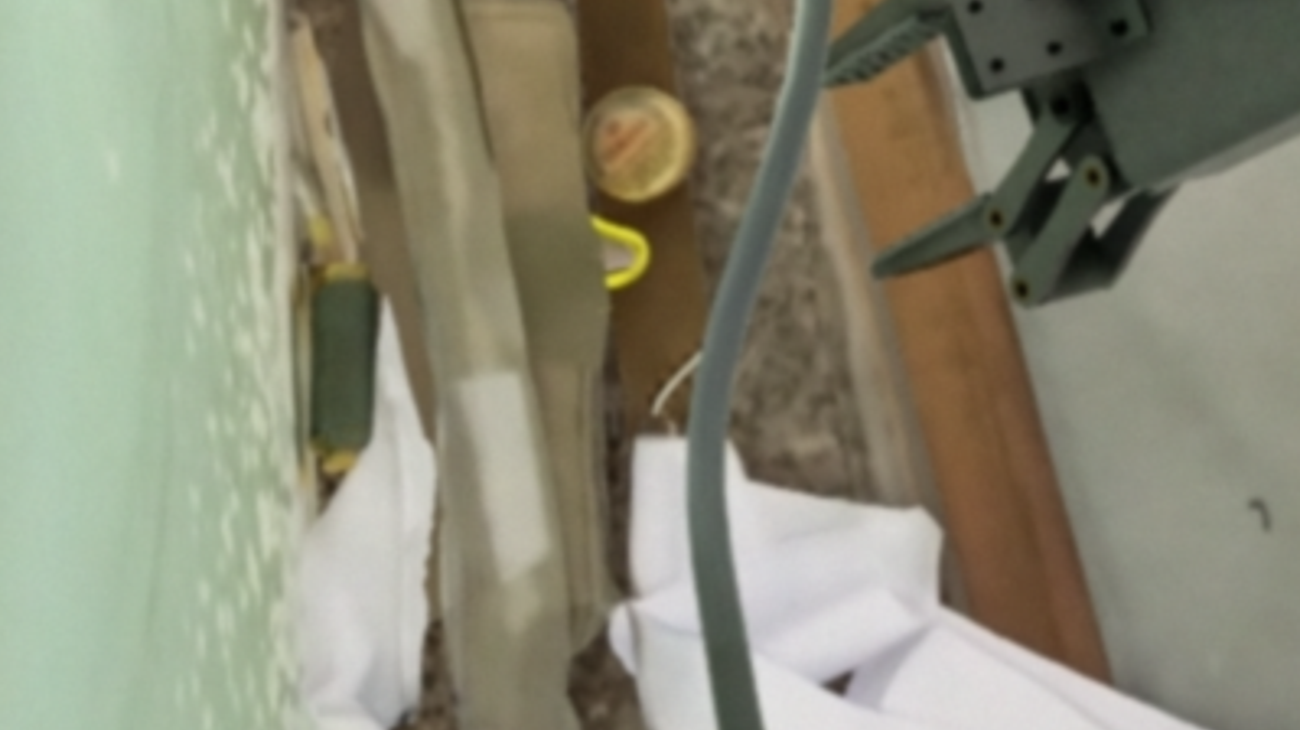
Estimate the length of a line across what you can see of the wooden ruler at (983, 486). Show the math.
True span ≈ 3.7 cm
Endpoints: (942, 498), (1055, 466)
Apparent span = √((1055 − 942)² + (498 − 466)²) = 117 px
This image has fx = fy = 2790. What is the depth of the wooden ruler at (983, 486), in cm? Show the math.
Distance = focal length × true span / apparent span = 2790 × 3.7 / 117 = 88.2 cm
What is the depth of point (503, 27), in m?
0.896
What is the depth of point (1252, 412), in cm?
88.0
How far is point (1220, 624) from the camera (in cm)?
86.1
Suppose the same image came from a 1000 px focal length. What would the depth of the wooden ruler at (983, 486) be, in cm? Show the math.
Distance = focal length × true span / apparent span = 1000 × 3.7 / 117 = 31.6 cm
